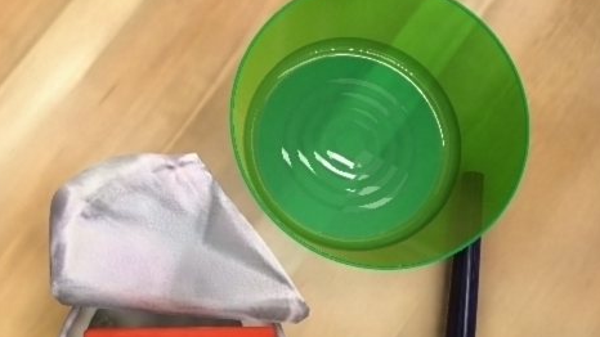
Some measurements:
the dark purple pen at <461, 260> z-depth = 13 inches
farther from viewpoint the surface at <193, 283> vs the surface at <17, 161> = The surface at <17, 161>
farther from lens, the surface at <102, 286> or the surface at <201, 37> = The surface at <201, 37>
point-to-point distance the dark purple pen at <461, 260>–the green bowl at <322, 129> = 3 inches
